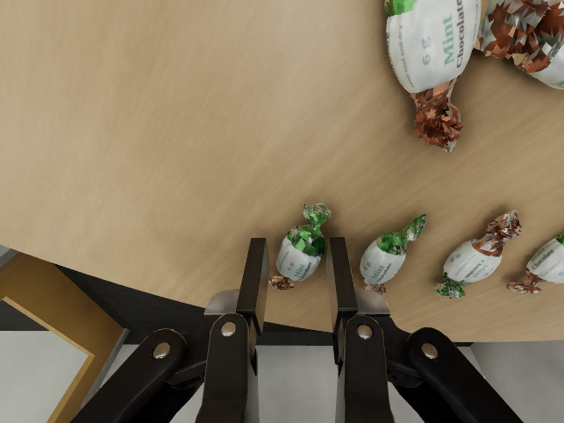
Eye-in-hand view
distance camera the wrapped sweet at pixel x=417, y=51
5.8 cm from the camera.
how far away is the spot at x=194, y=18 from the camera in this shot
Approximately 7.0 cm.
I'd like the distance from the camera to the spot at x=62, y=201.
11.6 cm from the camera.
